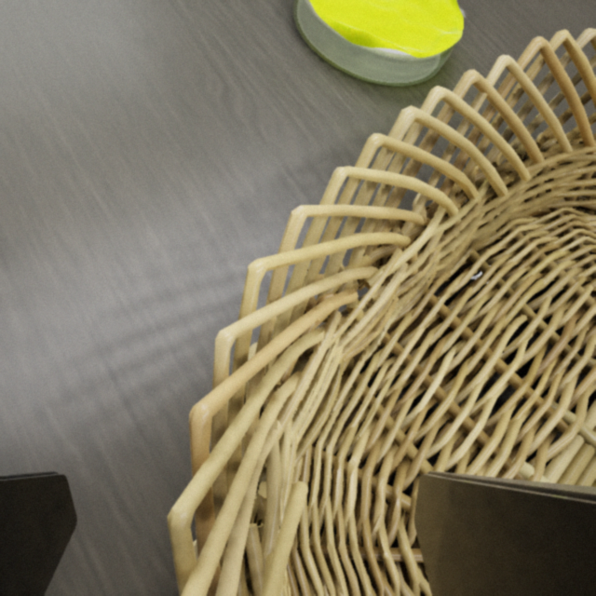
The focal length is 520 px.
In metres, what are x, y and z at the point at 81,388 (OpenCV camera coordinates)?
(-0.066, 0.028, 0.158)

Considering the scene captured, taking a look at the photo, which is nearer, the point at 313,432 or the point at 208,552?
the point at 208,552

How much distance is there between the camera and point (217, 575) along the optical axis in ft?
0.329

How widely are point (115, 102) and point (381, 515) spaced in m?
0.186

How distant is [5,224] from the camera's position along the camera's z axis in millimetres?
177

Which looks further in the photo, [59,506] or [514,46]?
[514,46]

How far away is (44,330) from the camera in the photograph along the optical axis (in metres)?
0.163

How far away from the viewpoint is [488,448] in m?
0.165

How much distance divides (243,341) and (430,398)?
86 millimetres

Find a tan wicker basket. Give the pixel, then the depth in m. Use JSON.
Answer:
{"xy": [245, 483], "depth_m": 0.099}

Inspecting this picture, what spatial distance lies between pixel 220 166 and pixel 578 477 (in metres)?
0.173

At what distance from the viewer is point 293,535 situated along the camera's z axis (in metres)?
0.113

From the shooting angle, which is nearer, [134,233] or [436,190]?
[436,190]

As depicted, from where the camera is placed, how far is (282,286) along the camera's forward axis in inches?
4.64

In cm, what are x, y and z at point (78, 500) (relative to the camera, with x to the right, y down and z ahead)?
(-6.1, 5.6, 14.4)

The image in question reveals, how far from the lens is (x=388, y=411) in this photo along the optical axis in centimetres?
16.3

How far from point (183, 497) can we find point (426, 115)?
0.112 m

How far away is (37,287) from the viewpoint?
0.169 m
